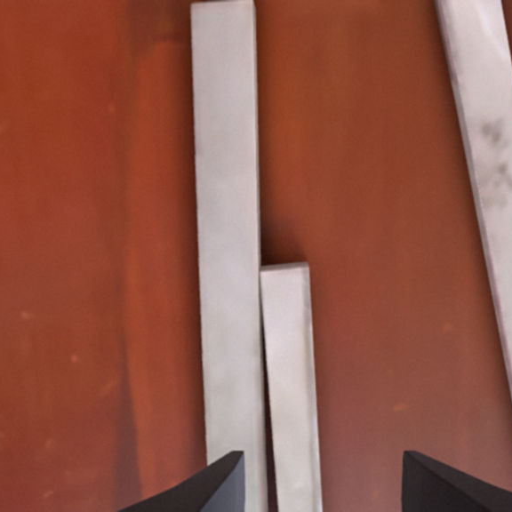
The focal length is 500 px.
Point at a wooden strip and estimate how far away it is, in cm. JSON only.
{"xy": [220, 173], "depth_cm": 13.4}
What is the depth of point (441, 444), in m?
0.158
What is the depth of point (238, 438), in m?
0.149
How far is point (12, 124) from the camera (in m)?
0.138
